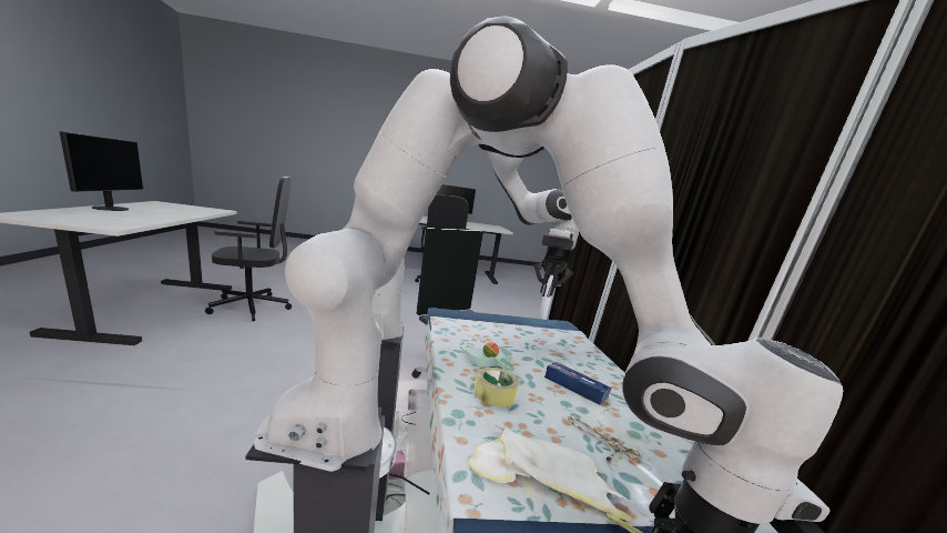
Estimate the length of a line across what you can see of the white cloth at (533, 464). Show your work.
Real size ≈ 23.9 cm
Opposite edges: (476, 447), (608, 488)
Size in pixels = √((608 − 476)² + (488 − 447)²) = 138 px
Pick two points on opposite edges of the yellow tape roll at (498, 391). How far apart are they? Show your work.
Real size ≈ 10.0 cm
Opposite edges: (475, 383), (517, 391)
Size in pixels = √((517 − 475)² + (391 − 383)²) = 43 px
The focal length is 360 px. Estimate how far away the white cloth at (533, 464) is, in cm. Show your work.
Distance from the camera = focal length × real size / size in pixels = 360 × 23.9 / 138 = 62.3 cm
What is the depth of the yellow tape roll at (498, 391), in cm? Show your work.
Distance from the camera = focal length × real size / size in pixels = 360 × 10.0 / 43 = 83.7 cm
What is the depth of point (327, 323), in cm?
53.4
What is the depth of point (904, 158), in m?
0.71
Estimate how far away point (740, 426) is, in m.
0.36
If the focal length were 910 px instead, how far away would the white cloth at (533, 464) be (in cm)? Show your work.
Distance from the camera = focal length × real size / size in pixels = 910 × 23.9 / 138 = 157.6 cm
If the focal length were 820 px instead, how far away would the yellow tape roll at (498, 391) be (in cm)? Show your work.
Distance from the camera = focal length × real size / size in pixels = 820 × 10.0 / 43 = 190.7 cm
